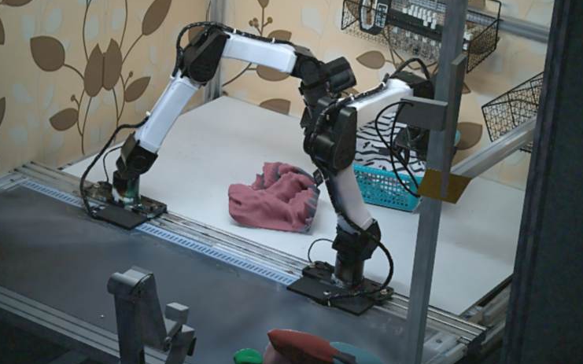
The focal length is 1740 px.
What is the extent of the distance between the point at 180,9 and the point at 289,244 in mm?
923

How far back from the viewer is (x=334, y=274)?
12.226 feet

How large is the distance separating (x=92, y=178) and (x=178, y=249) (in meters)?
0.421

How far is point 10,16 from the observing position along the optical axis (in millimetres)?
3980

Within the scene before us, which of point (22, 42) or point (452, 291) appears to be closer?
point (452, 291)

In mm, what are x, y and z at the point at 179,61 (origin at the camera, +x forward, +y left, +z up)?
(3924, 253, 272)

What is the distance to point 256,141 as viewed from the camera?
175.07 inches

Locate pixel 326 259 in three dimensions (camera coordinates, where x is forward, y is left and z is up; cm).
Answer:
(386.5, -7.9, -17.2)

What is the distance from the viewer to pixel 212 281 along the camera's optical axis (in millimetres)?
3714

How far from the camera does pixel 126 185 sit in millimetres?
3978

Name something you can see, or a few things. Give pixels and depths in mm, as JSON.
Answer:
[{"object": "black wire basket", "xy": [470, 42], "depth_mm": 4097}, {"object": "teal plastic basket", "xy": [392, 202], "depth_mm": 4118}]

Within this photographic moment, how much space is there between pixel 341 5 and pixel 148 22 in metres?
0.498

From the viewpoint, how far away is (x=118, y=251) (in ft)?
12.487

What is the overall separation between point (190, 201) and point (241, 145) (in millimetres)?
377

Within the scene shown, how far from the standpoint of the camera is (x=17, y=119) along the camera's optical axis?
161.80 inches

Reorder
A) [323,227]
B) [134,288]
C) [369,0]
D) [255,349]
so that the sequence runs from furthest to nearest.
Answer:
1. [369,0]
2. [323,227]
3. [255,349]
4. [134,288]

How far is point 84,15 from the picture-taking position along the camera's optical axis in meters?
4.211
